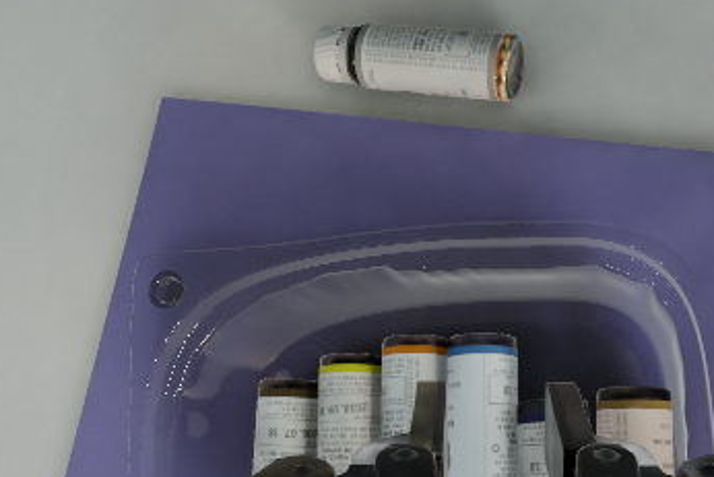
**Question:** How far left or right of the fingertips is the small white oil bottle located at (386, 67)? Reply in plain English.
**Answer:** The lateral offset of the small white oil bottle located at (386, 67) from the gripper fingertips is 37 mm to the left.

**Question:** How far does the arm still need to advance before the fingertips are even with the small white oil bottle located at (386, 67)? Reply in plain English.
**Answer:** For the fingertips to be even with the small white oil bottle located at (386, 67), the arm must advance 129 mm.

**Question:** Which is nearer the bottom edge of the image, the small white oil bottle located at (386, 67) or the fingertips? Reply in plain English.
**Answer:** The fingertips are closer to the bottom edge than the small white oil bottle located at (386, 67).

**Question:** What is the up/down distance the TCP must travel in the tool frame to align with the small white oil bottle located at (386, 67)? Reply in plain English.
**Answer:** The gripper's vertical error to the small white oil bottle located at (386, 67), expressed in its own frame, is 81 mm up.

